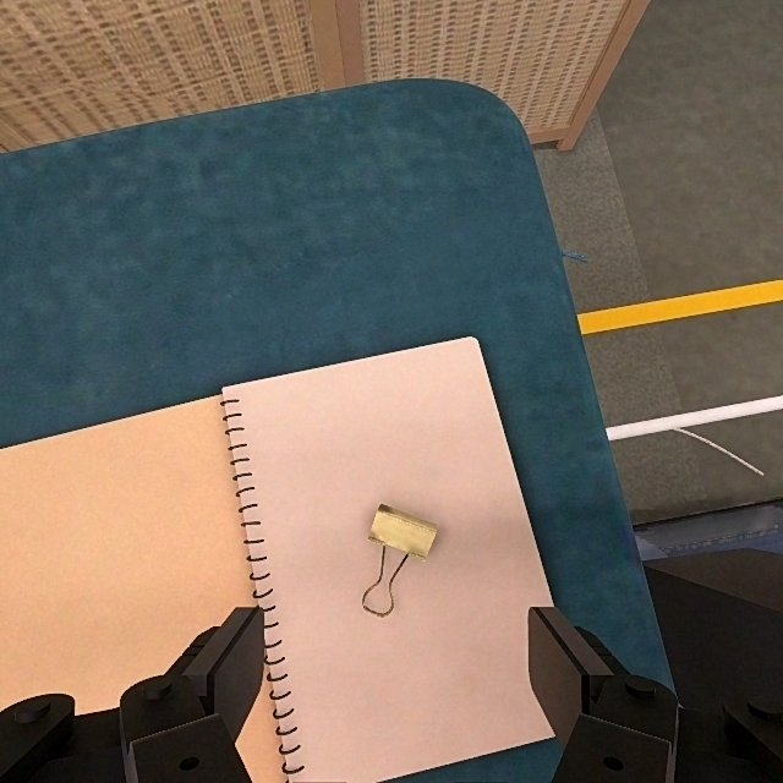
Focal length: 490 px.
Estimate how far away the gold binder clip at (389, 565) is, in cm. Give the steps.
Physical size ≈ 5.4 cm
Edge pixels: (372, 614), (409, 513)
Size in the image = sqrt((409 - 372)^2 + (614 - 513)^2) = 108 px
Distance from the camera = focal length * physical size / size in the image = 490 * 5.4 / 108 = 24.5 cm
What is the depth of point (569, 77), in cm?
92.2
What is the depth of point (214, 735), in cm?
7.0
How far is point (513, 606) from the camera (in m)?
0.254
